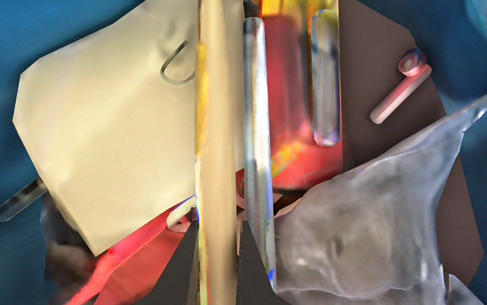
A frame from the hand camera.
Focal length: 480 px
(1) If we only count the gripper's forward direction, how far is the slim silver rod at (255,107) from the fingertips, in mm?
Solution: Around 43 millimeters to go.
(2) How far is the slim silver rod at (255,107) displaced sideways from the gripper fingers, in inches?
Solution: 0.4 inches right, approximately.
